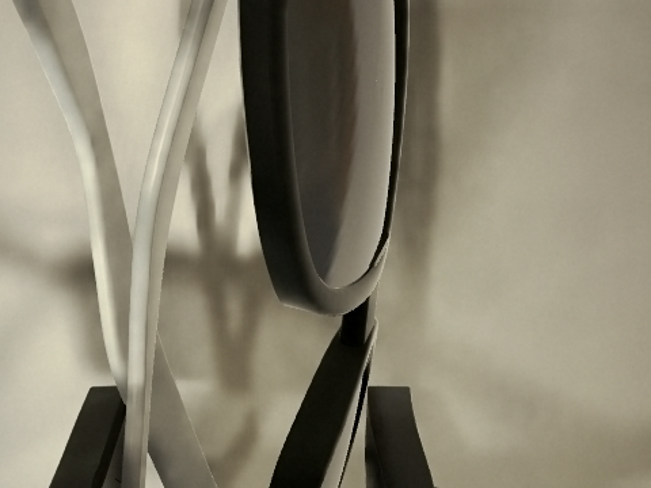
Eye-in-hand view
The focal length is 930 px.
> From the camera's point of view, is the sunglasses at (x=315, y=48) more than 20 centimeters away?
No
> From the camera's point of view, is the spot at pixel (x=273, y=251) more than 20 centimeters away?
No
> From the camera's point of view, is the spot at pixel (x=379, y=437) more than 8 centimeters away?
Yes
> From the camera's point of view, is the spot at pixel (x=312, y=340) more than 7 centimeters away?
Yes
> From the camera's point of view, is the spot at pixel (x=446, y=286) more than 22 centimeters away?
No
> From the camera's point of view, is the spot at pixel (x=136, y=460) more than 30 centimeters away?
No
